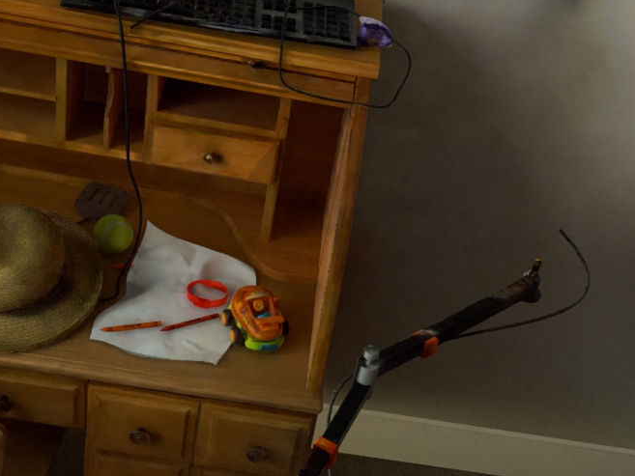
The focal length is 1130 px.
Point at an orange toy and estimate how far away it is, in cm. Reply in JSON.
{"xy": [257, 332], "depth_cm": 179.1}
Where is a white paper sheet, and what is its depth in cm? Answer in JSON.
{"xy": [163, 299], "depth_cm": 186.3}
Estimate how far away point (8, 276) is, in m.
1.698
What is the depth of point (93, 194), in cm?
204.6
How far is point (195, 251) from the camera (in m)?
1.919
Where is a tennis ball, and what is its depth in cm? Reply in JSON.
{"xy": [107, 236], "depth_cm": 188.7}
